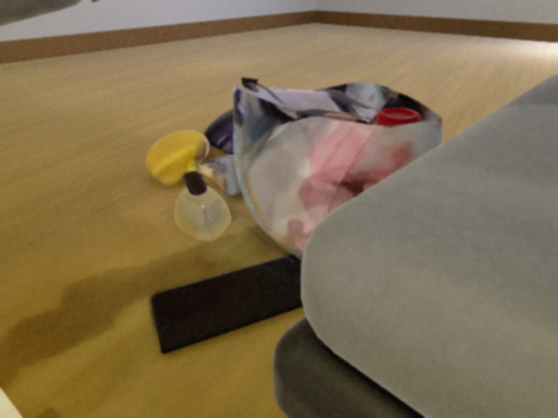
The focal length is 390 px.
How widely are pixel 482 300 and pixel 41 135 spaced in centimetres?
93.3

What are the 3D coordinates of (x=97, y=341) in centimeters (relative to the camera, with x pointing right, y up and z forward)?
(-16.9, -12.3, 36.4)

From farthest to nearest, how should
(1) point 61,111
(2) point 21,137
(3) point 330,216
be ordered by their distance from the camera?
(1) point 61,111 → (2) point 21,137 → (3) point 330,216

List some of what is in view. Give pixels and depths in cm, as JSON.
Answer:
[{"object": "black phone", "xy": [244, 302], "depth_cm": 39.4}, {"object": "small translucent container", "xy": [207, 208], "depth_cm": 49.0}, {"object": "yellow rounded toy", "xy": [183, 151], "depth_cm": 63.2}]

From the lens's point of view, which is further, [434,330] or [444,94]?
[444,94]

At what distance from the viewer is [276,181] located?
381 mm

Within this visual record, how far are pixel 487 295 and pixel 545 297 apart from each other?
0.018 m

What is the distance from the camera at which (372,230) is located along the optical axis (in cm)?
17.3

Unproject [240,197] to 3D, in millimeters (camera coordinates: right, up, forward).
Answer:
(-59, 17, 597)

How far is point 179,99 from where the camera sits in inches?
42.42

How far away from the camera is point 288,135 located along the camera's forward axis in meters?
0.347

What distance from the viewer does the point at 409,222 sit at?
17.1 cm

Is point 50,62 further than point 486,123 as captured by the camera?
Yes

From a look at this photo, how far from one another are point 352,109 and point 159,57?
1398 millimetres

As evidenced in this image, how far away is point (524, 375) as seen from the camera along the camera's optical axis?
0.127 m

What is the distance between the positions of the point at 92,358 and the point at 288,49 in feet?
5.530

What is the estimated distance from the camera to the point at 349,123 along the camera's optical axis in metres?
0.316

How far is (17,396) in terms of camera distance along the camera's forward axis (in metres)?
0.317
